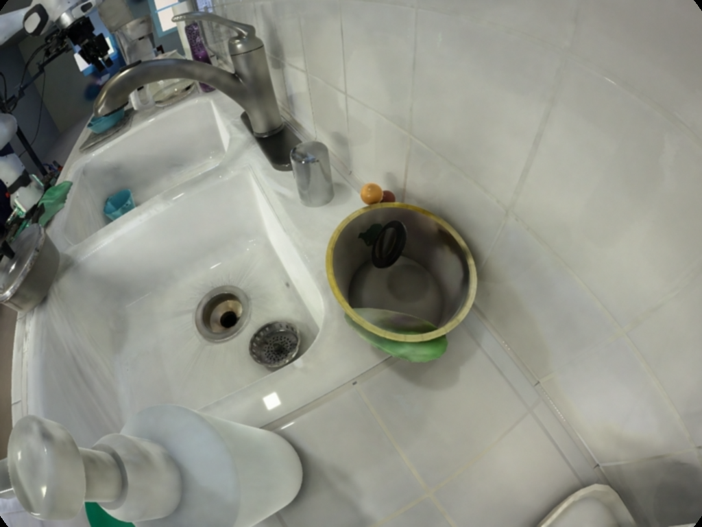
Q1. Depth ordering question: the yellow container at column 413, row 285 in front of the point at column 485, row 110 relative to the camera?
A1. nope

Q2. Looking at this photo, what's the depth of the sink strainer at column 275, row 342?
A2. 0.447 m

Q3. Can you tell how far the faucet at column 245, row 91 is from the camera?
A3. 0.379 m

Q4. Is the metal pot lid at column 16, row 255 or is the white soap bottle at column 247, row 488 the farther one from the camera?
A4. the metal pot lid

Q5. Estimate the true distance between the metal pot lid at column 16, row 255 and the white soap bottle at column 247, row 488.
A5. 0.536 m

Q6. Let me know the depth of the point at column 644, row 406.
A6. 0.110 m

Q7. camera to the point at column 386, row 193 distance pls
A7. 0.294 m

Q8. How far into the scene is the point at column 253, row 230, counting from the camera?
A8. 0.563 m

